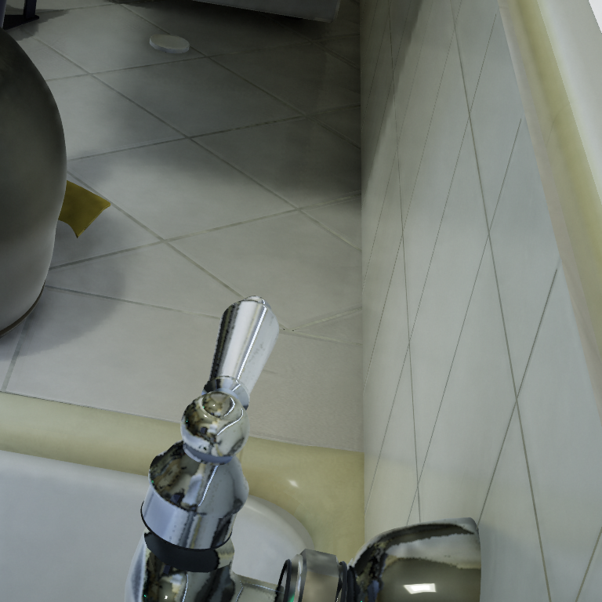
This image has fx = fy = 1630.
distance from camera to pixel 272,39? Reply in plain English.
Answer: In camera coordinates, pixel 272,39 has a depth of 1287 mm.
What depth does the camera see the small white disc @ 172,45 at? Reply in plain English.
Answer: Seen from the camera, the small white disc @ 172,45 lies at a depth of 1225 mm.
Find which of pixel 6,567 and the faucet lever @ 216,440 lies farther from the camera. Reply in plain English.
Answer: In terms of distance to the camera, between pixel 6,567 and the faucet lever @ 216,440 the larger belongs to pixel 6,567.
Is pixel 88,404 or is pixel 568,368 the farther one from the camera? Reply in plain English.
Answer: Of pixel 88,404 and pixel 568,368, the one with the larger depth is pixel 88,404.
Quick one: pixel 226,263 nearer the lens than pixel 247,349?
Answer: No
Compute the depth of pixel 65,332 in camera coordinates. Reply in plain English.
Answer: The image puts pixel 65,332 at a depth of 851 mm.
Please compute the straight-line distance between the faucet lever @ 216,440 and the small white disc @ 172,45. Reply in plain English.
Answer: Measured point to point, the faucet lever @ 216,440 and the small white disc @ 172,45 are 798 mm apart.
